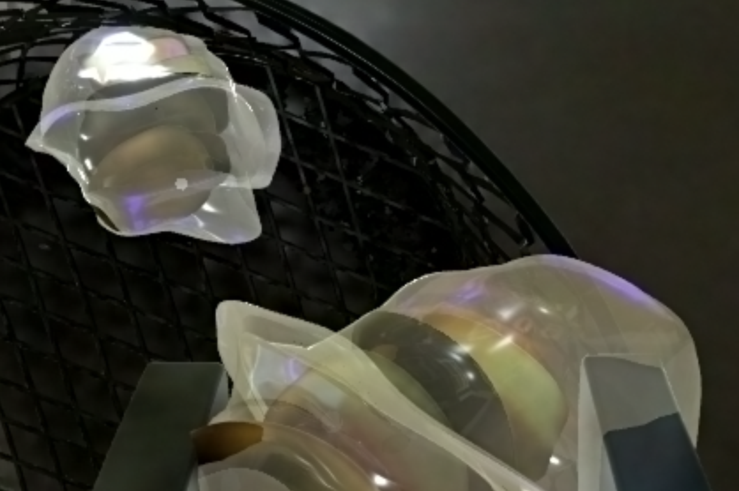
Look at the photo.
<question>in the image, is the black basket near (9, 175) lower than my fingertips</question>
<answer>No.</answer>
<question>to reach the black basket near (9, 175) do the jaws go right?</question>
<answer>No.</answer>
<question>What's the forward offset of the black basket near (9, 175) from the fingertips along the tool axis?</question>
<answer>14.2 cm.</answer>
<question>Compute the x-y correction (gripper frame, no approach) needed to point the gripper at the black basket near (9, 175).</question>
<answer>Left 8.2 cm, down 2.1 cm.</answer>
